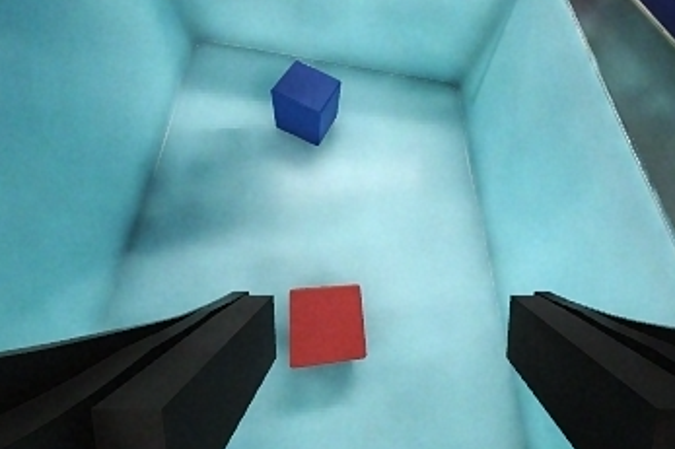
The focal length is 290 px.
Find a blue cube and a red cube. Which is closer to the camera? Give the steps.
Blue cube: at (316, 94), depth ≈ 18.3 cm
Red cube: at (319, 315), depth ≈ 13.2 cm
Depths: 13.2 < 18.3
Closer to the camera: red cube
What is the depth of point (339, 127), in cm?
21.9
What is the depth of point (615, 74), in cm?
20.2
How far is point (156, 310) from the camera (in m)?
0.15
